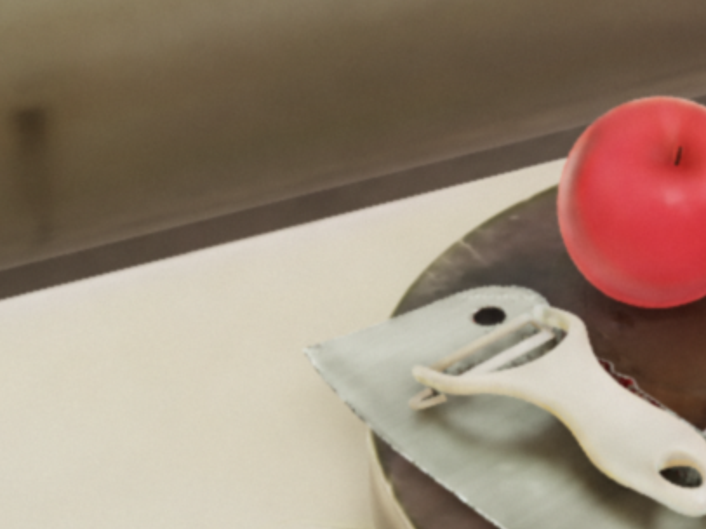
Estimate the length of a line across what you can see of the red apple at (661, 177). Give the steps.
Actual size ~ 7.4 cm
Opposite edges: (661, 97), (661, 307)
Apparent size = 307 - 97 = 210 px
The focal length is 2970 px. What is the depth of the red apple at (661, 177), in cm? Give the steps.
Distance from the camera = focal length * actual size / apparent size = 2970 * 7.4 / 210 = 104.7 cm
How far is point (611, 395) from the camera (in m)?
1.01
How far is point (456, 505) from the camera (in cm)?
99.5
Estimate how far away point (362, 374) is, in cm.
104.7
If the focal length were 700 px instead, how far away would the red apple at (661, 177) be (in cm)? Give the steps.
Distance from the camera = focal length * actual size / apparent size = 700 * 7.4 / 210 = 24.7 cm
